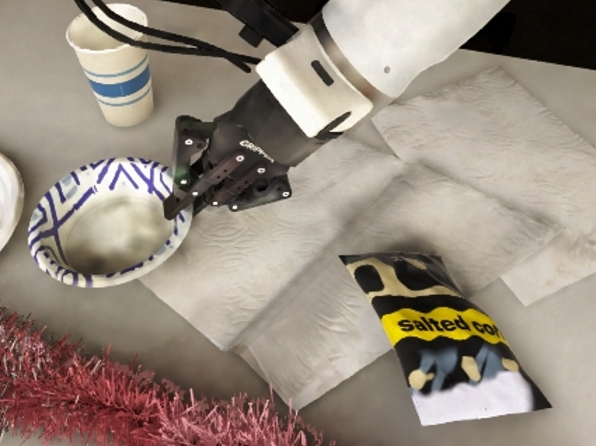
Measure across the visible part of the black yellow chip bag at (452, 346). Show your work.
True size ≈ 15.1 cm
Edges: (406, 252), (487, 417)
Apparent size = sqrt((487 - 406)^2 + (417 - 252)^2) = 184 px
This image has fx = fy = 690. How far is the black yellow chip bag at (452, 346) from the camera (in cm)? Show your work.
Depth = focal length * true size / apparent size = 690 * 15.1 / 184 = 56.6 cm
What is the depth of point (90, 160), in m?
0.766
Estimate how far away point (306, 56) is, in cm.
47.8
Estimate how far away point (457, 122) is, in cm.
75.6
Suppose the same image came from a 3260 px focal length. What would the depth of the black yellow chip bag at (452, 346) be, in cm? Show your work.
Depth = focal length * true size / apparent size = 3260 * 15.1 / 184 = 267.5 cm
